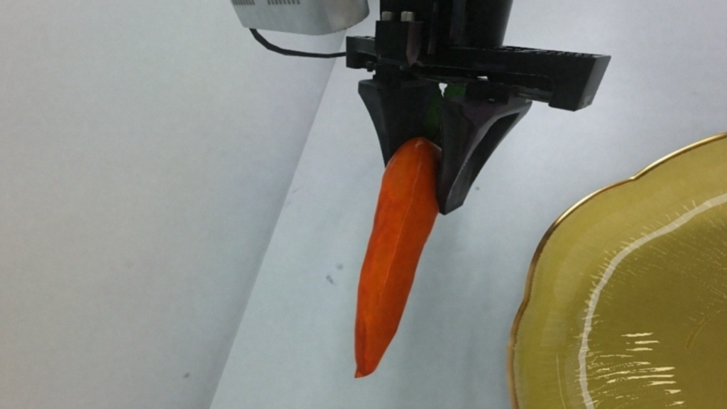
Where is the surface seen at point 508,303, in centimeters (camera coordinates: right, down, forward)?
(10.1, 6.9, 20.4)

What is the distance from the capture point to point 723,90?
0.19 metres

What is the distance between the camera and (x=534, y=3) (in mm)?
323

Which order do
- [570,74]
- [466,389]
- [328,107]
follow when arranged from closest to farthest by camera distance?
1. [570,74]
2. [466,389]
3. [328,107]

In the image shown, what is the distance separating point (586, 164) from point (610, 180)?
1.9cm

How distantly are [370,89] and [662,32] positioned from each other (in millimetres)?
250

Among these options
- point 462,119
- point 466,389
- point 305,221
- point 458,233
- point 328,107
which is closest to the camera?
point 462,119

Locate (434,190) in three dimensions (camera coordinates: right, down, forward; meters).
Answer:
(0.043, -0.008, 0.176)

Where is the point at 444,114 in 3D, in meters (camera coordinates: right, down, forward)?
(0.038, -0.043, 0.140)

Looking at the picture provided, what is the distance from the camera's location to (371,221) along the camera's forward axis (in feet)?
1.00

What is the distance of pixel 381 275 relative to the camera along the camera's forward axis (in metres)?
0.17

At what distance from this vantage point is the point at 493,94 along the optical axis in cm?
13.6

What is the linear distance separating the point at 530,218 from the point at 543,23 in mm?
220

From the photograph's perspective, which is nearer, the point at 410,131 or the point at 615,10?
the point at 410,131

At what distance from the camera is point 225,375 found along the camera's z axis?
31.7 cm

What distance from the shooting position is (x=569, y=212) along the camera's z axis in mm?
172

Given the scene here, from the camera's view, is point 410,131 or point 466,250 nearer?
point 410,131

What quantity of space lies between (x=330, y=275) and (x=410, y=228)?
15.8 centimetres

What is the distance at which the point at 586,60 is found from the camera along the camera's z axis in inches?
4.18

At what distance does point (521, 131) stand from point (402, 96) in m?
0.14

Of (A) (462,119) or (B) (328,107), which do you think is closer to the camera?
(A) (462,119)

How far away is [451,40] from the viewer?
0.411 feet

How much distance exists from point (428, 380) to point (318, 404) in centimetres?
10.0
